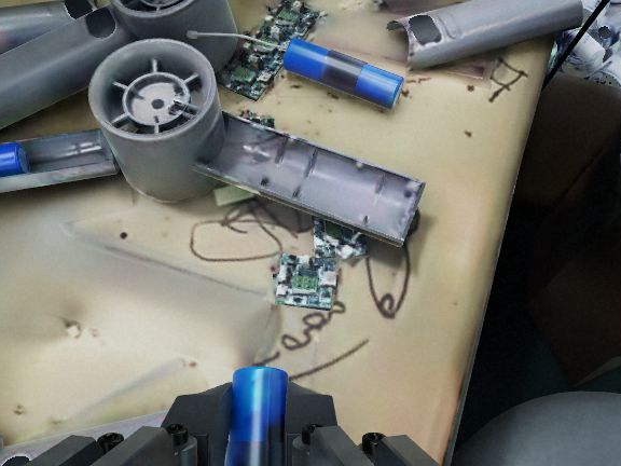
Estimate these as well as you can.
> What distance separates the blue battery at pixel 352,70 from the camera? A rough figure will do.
About 30cm.
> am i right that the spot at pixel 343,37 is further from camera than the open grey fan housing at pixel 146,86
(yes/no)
Yes.
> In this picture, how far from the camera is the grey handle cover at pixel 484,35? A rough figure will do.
About 32cm.
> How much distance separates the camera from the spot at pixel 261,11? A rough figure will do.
About 34cm.
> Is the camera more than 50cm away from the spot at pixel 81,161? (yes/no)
No.
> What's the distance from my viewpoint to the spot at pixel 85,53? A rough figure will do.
About 28cm.
